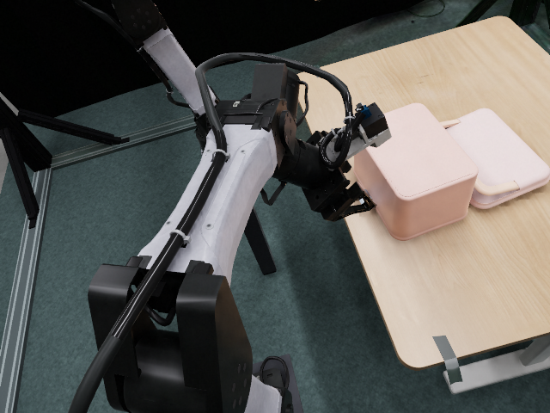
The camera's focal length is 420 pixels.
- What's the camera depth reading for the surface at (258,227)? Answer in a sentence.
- The distance from the camera to the surface at (258,227) is 1.23 m.
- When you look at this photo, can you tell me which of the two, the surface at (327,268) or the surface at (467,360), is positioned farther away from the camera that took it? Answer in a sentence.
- Depth comparison of the surface at (327,268) and the surface at (467,360): the farther is the surface at (327,268).
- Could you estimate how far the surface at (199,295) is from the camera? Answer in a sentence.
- The camera is separated from the surface at (199,295) by 0.26 m.
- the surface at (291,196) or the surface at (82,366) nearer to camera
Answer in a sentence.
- Comparing the surface at (291,196) with the surface at (82,366), the nearer to the camera is the surface at (82,366).
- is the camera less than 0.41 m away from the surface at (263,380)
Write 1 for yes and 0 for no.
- 0
